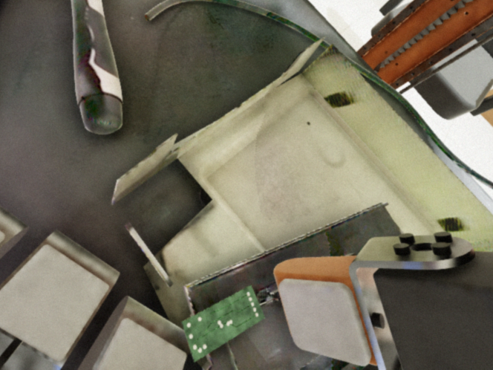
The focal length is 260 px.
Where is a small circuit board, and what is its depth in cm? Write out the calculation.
Location: (243, 305)
Endpoints: (187, 342), (259, 304)
Size in the image = √((259 - 187)² + (342 - 304)²) = 81 px
Physical size ≈ 3.2 cm
Depth = focal length · physical size / size in the image = 260 · 3.2 / 81 = 10.3 cm
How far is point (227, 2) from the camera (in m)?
0.215
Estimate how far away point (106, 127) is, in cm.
13.0
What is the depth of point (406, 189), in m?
0.194
